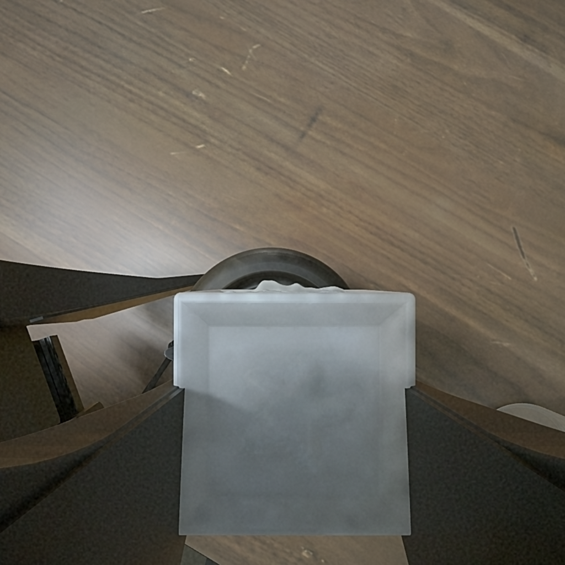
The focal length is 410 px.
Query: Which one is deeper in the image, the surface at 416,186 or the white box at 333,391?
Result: The surface at 416,186
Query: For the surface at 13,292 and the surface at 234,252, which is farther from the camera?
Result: The surface at 234,252
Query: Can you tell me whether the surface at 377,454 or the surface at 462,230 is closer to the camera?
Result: The surface at 377,454
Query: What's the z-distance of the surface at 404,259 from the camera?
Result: 27.0 cm
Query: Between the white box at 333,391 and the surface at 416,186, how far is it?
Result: 21.7 cm
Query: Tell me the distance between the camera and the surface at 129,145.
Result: 26.9 cm
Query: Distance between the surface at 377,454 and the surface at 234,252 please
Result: 19.5 cm
